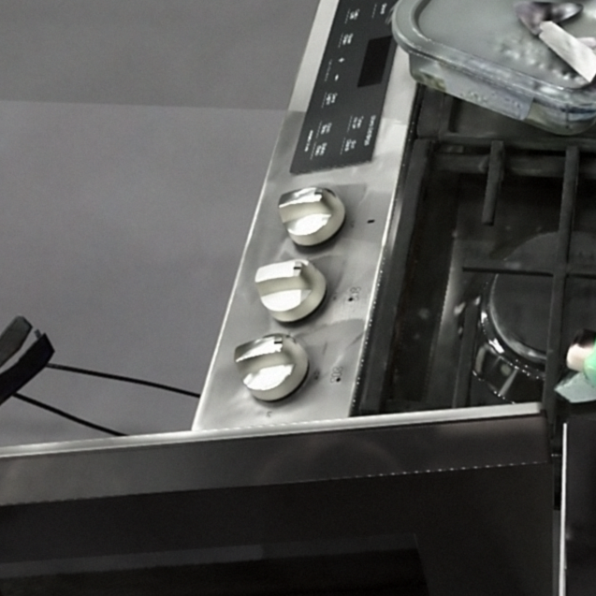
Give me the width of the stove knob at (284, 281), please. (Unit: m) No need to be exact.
Approx. 0.05 meters.
